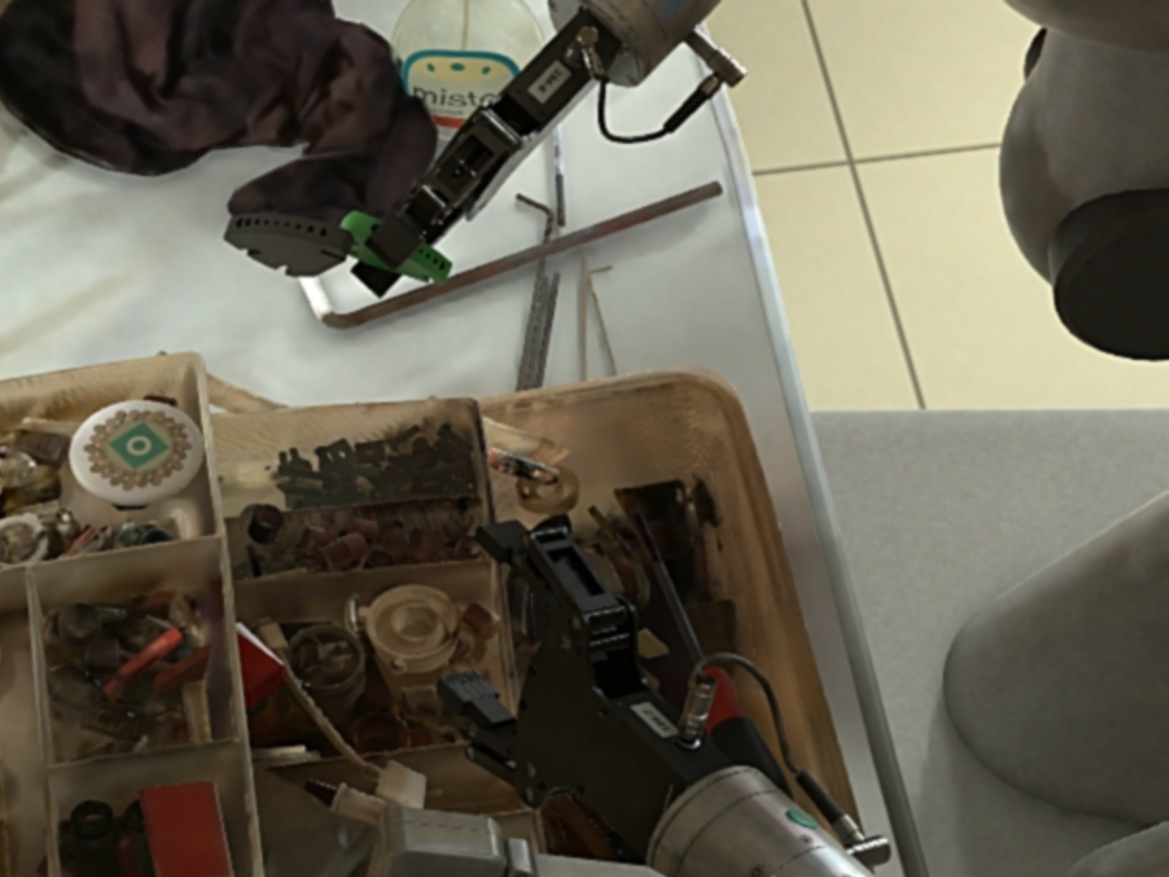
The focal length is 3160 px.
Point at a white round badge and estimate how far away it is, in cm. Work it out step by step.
Location: (152, 435)
Edge pixels: (68, 452), (202, 452)
Size in pixels = 202 − 68 = 134 px
Real size ≈ 5.9 cm
Depth = focal length × real size / size in pixels = 3160 × 5.9 / 134 = 139.1 cm
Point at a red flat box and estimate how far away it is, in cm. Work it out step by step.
Location: (179, 847)
Edge pixels: (149, 843), (223, 828)
Size in pixels = √((223 − 149)² + (843 − 828)²) = 76 px
Real size ≈ 3.0 cm
Depth = focal length × real size / size in pixels = 3160 × 3.0 / 76 = 124.7 cm
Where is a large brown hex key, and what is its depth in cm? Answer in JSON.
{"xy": [671, 203], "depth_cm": 171.1}
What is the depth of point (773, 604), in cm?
144.5
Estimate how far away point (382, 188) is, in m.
1.720
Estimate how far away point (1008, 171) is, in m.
1.447
